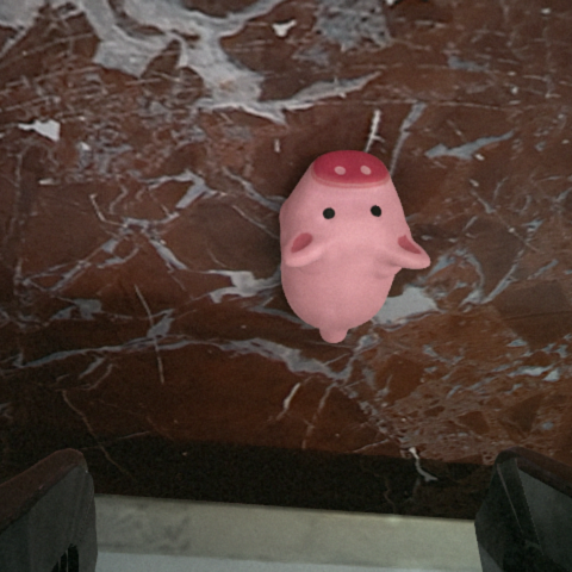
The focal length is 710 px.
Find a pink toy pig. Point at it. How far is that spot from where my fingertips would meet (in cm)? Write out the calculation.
Where the fingertips would meet: at (284, 490), depth ≈ 10.1 cm
Pink toy pig: at (359, 205), depth ≈ 16.8 cm
Forward = object depth − fingertip depth = 16.8 − 10.1 = 6.7 cm
Right of the fingertips ≈ 2.3 cm
Down from the fingertips ≈ -4.9 cm
Distance = √(forward² + right² + down²) = √(6.7² + 2.3² + (-4.9)²) = 8.6 cm
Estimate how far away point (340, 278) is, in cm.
17.4
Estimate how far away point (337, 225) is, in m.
0.167
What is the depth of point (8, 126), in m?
0.170
